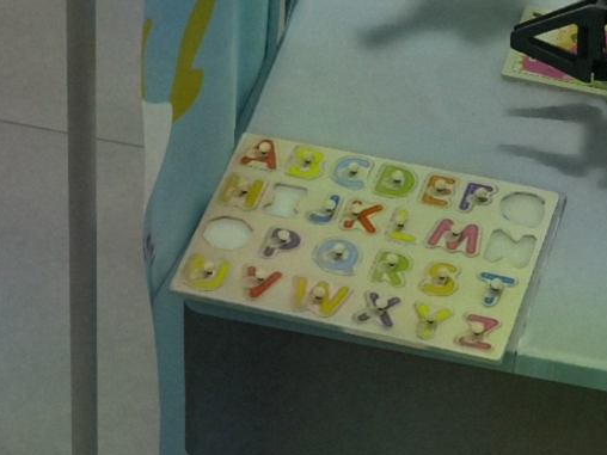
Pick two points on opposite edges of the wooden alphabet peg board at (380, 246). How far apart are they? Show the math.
Physical size ~ 29.1 cm
Endpoints: (205, 209), (531, 279)
Apparent size = sqrt((531 - 205)**2 + (279 - 209)**2) = 333 px
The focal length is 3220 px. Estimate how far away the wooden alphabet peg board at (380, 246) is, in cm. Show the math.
Distance from the camera = focal length * physical size / apparent size = 3220 * 29.1 / 333 = 281.4 cm
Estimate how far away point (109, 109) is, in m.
4.058
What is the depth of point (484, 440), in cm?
279.7
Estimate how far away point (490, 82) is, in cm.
295.7
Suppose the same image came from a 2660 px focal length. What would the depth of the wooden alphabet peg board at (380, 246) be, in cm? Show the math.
Distance from the camera = focal length * physical size / apparent size = 2660 * 29.1 / 333 = 232.5 cm
